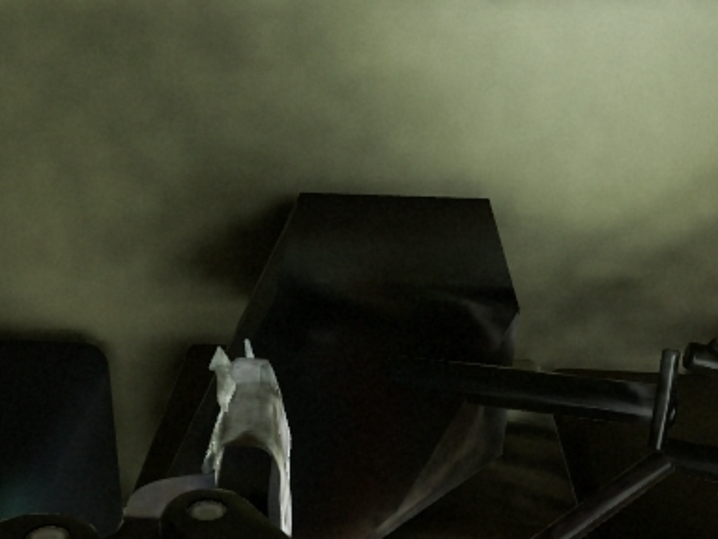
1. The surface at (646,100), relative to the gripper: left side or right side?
right
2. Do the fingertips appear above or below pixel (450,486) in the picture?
above
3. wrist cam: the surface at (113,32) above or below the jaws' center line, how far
6.2 cm up
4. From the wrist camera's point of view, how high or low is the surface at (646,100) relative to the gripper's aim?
4.3 cm up
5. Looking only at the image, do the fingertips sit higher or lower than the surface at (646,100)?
lower
